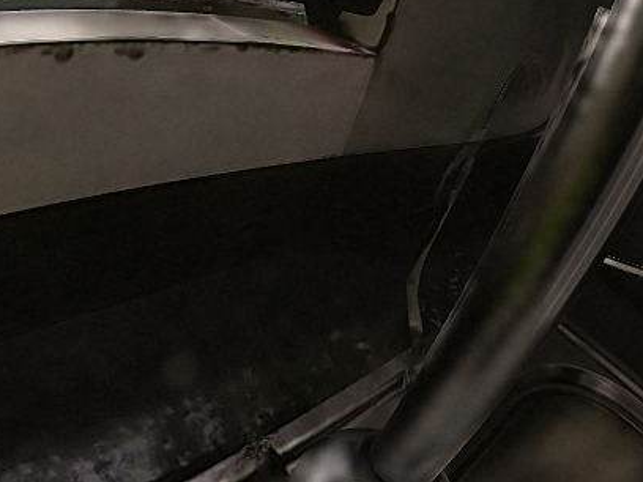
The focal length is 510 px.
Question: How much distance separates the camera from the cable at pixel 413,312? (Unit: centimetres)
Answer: Around 29.7 centimeters.

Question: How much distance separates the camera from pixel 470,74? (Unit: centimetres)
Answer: Around 39.2 centimeters.

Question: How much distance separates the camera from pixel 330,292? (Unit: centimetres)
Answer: Around 33.0 centimeters.

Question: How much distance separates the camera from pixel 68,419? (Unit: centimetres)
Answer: Around 19.4 centimeters.

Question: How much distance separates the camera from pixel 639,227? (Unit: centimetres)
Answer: Around 44.1 centimeters.

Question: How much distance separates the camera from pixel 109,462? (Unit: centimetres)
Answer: Around 18.5 centimeters.

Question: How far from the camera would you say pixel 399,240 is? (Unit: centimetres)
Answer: Around 41.7 centimeters.

